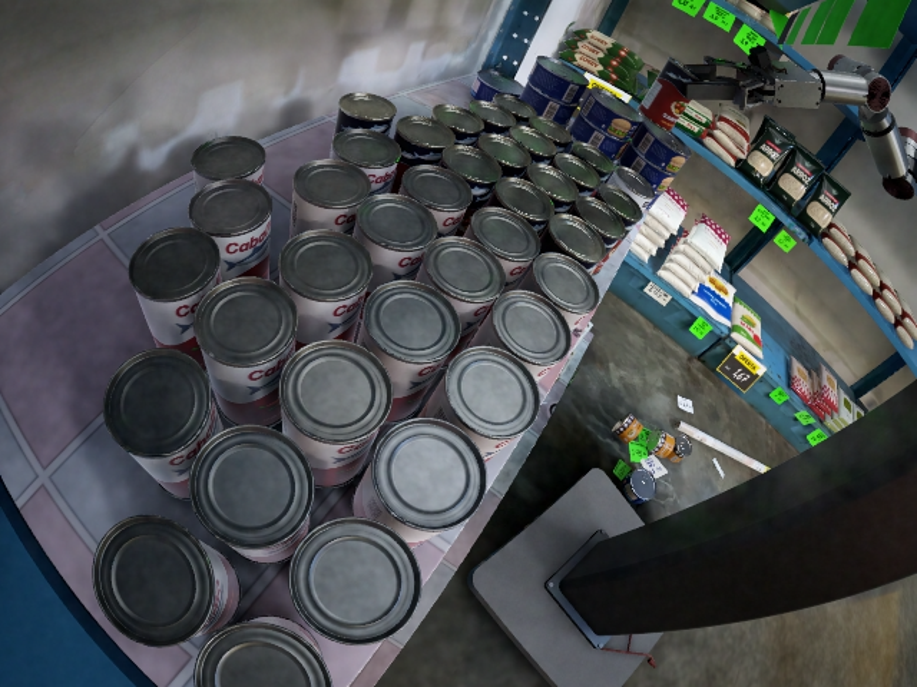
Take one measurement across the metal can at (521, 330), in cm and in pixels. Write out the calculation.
Actual size ≈ 5.5 cm
Opposite edges: (488, 314), (567, 354)
Size in pixels = √((567 - 488)² + (354 - 314)²) = 89 px
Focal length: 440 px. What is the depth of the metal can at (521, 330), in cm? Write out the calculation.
Distance from the camera = focal length · actual size / size in pixels = 440 · 5.5 / 89 = 27.2 cm
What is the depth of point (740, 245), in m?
1.495
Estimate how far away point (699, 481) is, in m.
1.109
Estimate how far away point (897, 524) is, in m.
0.252
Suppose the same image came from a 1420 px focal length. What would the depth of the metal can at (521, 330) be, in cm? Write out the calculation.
Distance from the camera = focal length · actual size / size in pixels = 1420 · 5.5 / 89 = 87.8 cm
